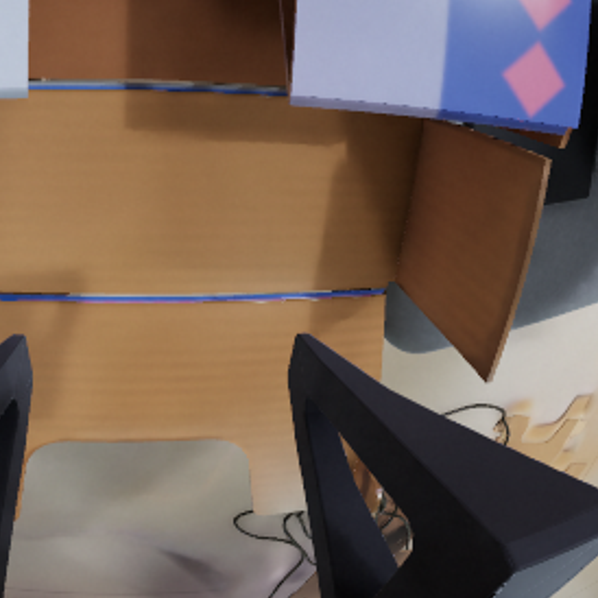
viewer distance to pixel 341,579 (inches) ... 3.7
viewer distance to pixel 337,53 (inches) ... 4.6
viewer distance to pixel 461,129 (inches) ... 7.5
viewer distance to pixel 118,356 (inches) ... 8.7
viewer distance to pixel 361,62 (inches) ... 4.7
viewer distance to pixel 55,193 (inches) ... 7.1
